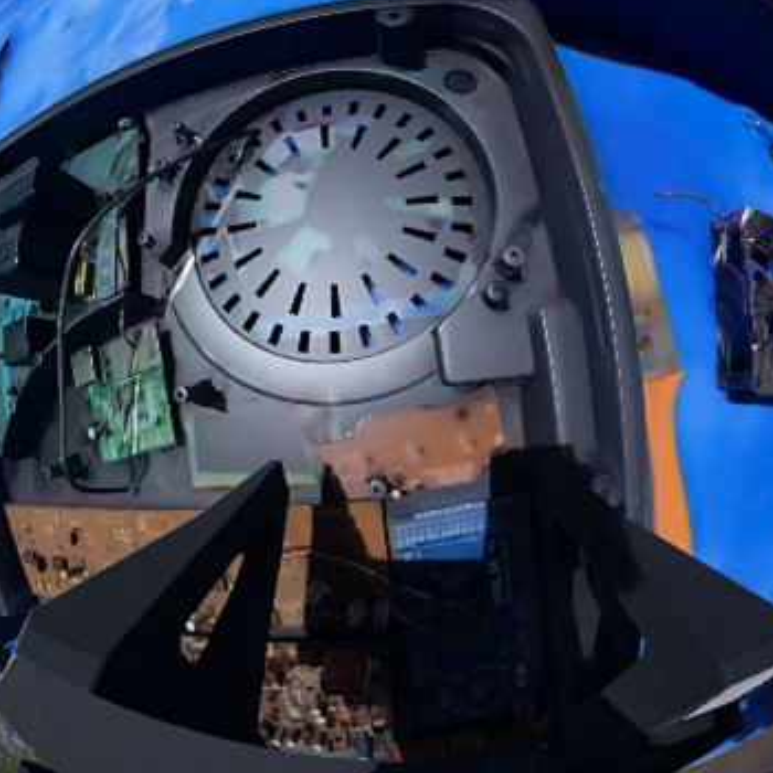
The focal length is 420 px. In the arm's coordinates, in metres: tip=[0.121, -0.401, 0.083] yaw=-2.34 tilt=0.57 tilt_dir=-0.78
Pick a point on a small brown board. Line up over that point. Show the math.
Small brown board: pixel (449, 438)
Where the gripper would land: (411, 461)
Gap right in the image ≈ 0.012 m
Gap up in the image ≈ 0.008 m
Image right, in the arm's axes = (cos(yaw), sin(yaw)) = (cos(-2.34), sin(-2.34)) = (-0.696, -0.718)
Image up, in the arm's axes = (-sin(yaw), cos(yaw)) = (0.718, -0.696)
Move = gap right × image right + gap up × image up = 0.012 × (-0.696, -0.718) + 0.008 × (0.718, -0.696) = (-0.003, -0.014) m
Target = tip + move = (0.121, -0.401) + (-0.003, -0.014) = (0.118, -0.415) m
Distance to move = √((-0.003)² + (-0.014)²) = 0.014 m
Lined up already (within 0.02 m)? 0.014 < 0.02, so yes
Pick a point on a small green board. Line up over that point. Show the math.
Small green board: pixel (111, 378)
Where the gripper would land: (411, 461)
Gap right in the image ≈ -0.119 m
Gap up in the image ≈ 0.027 m
Image right, in the arm's axes = (cos(yaw), sin(yaw)) = (cos(-2.34), sin(-2.34)) = (-0.696, -0.718)
Image up, in the arm's axes = (-sin(yaw), cos(yaw)) = (0.718, -0.696)
Move = gap right × image right + gap up × image up = -0.119 × (-0.696, -0.718) + 0.027 × (0.718, -0.696) = (0.102, 0.067) m
Target = tip + move = (0.121, -0.401) + (0.102, 0.067) = (0.223, -0.334) m
Distance to move = √(0.102² + 0.067²) = 0.122 m
Lined up already (within 0.02 m)? 0.122 ≥ 0.02, so no
